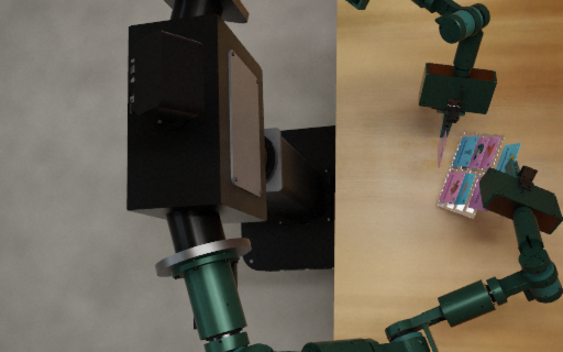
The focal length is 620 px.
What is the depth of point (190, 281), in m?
1.031
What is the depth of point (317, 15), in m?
2.552
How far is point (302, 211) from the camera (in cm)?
185.3
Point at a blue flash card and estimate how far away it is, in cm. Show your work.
Location: (468, 184)
Edges: (459, 204), (470, 174)
Span in the image = sqrt((470 - 459)**2 + (204 - 174)**2) = 32 px
Real span ~ 7.8 cm
Distance = focal length * real span / span in the image = 620 * 7.8 / 32 = 151.1 cm
